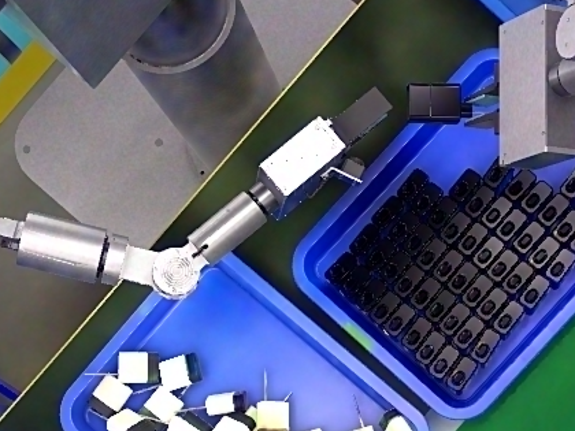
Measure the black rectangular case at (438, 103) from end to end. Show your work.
Real size: about 7.3 cm
Edges: (406, 103), (471, 103)
Size in the image = 471 - 406 = 65 px
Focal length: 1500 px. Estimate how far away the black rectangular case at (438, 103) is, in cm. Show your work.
Distance from the camera = focal length * real size / size in the image = 1500 * 7.3 / 65 = 168.5 cm
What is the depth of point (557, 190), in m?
1.88
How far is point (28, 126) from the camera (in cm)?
239.1
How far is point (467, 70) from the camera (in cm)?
188.8
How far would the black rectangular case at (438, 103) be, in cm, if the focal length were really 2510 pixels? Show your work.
Distance from the camera = focal length * real size / size in the image = 2510 * 7.3 / 65 = 281.9 cm
